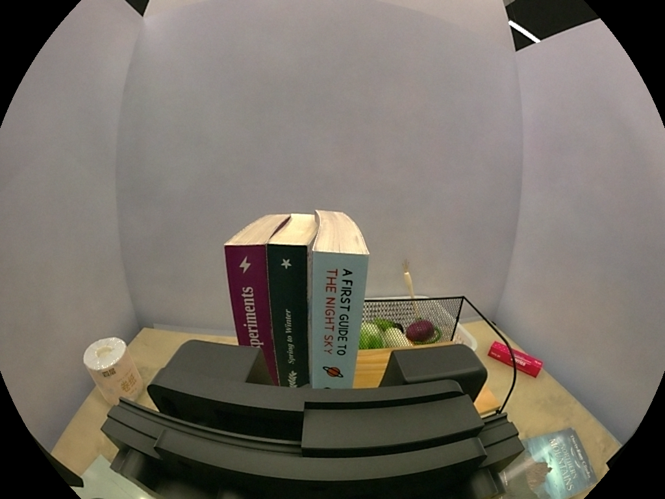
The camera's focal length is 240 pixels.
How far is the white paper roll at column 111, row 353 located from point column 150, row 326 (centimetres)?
Roughly 30.7 centimetres.
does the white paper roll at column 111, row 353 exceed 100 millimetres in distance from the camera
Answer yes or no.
Yes.
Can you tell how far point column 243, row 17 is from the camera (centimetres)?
Roughly 39.6 centimetres.
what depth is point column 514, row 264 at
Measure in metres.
Roughly 0.647 metres.
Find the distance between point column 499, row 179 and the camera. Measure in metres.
Roughly 0.593 metres.
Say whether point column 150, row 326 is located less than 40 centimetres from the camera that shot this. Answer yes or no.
No.
